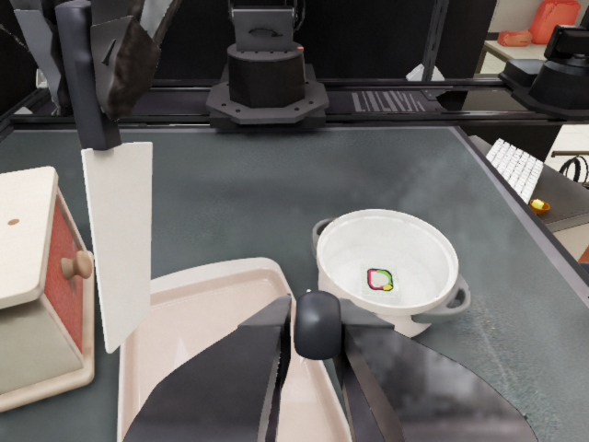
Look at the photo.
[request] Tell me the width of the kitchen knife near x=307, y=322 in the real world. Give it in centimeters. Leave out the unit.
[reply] 1.2
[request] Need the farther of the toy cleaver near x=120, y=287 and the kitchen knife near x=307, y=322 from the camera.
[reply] toy cleaver
